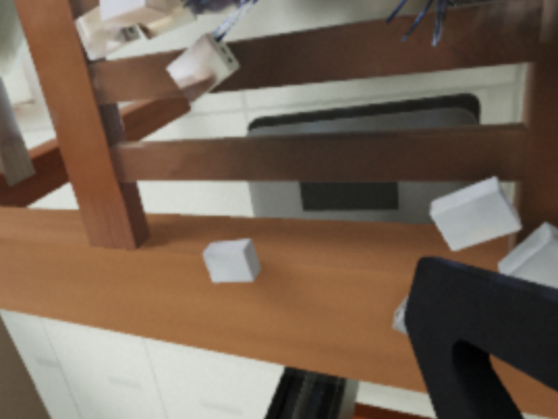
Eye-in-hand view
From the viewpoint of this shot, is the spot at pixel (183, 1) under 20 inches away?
Yes.
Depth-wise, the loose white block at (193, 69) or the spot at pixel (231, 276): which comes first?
The loose white block at (193, 69).
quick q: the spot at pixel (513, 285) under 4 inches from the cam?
Yes.
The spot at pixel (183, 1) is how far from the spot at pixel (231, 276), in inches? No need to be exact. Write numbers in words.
Seven inches.
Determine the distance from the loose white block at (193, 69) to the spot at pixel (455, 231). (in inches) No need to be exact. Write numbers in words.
Six inches.
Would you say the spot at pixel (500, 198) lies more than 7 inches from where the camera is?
Yes.
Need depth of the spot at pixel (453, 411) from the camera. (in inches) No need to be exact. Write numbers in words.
Three inches.
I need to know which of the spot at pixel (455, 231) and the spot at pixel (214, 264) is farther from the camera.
The spot at pixel (214, 264).
